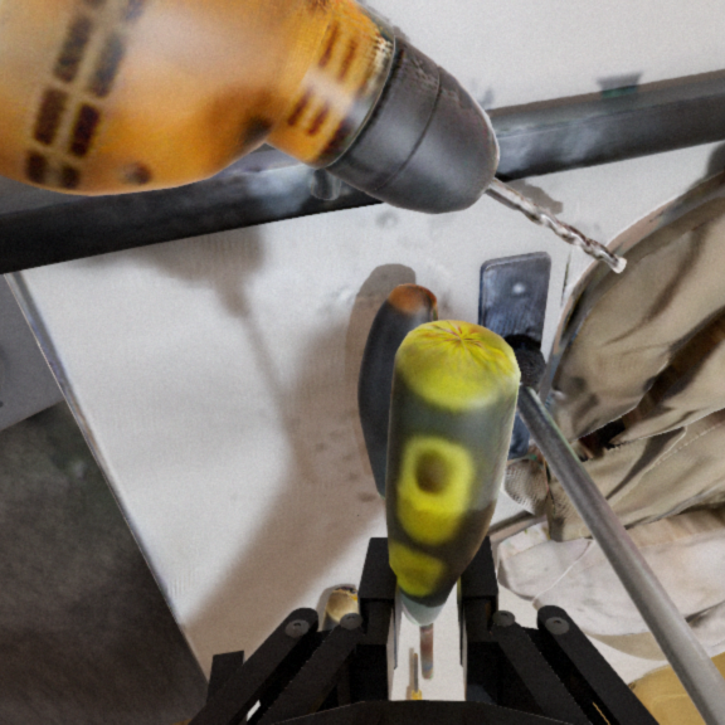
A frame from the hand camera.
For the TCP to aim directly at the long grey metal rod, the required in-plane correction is 2.9 in to the right and 2.0 in down.
